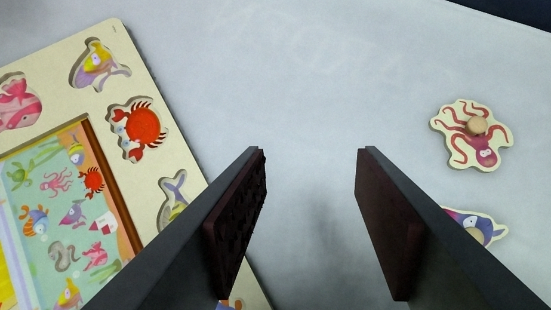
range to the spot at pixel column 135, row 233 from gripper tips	14 centimetres.
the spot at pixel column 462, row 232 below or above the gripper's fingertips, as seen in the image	Below.
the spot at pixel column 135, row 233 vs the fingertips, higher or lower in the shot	Lower.
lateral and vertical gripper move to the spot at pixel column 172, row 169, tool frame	Left 10 centimetres, down 3 centimetres.
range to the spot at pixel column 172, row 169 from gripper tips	13 centimetres.
